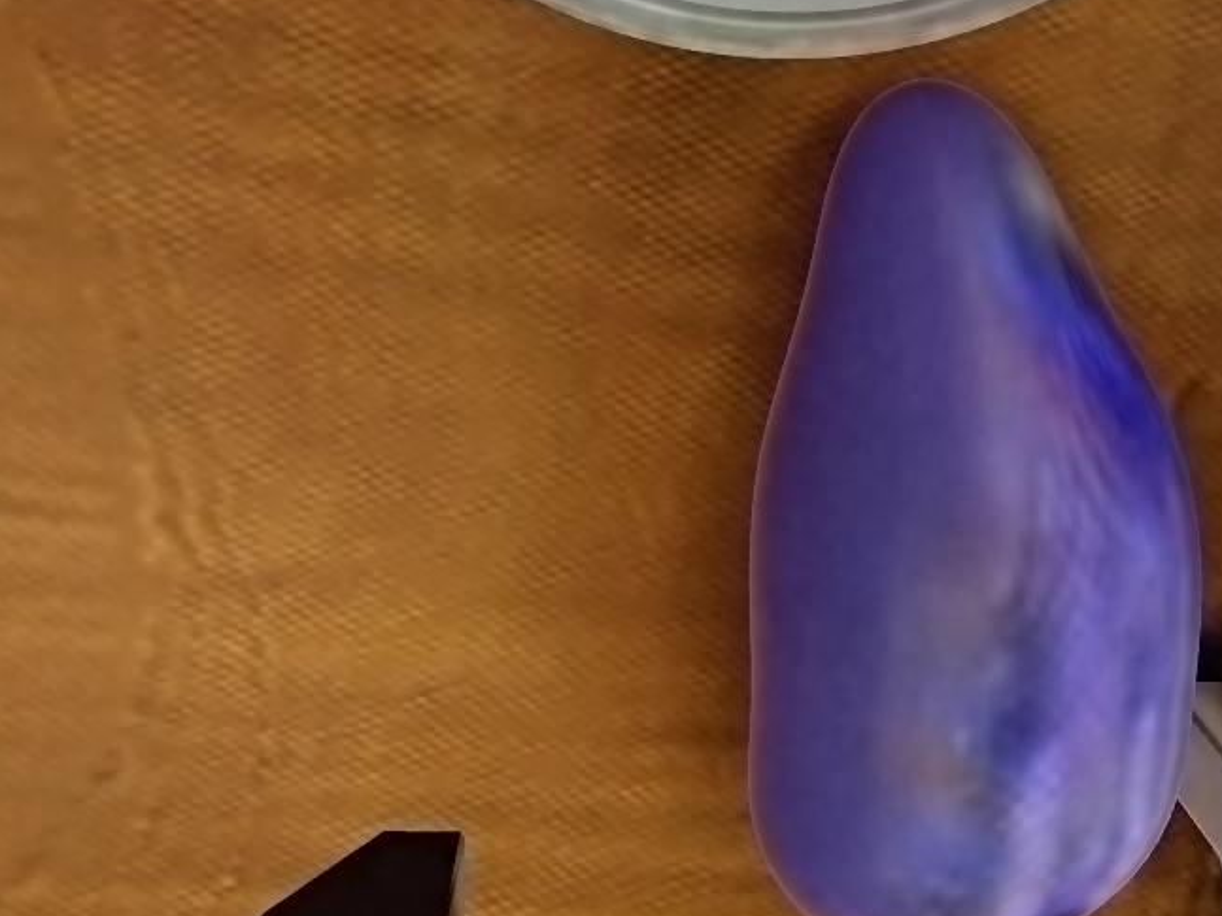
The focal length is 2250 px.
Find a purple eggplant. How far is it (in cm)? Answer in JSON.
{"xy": [930, 773], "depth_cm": 17.8}
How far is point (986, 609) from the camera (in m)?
0.173
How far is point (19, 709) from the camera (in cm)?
20.3
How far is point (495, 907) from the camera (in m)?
0.222
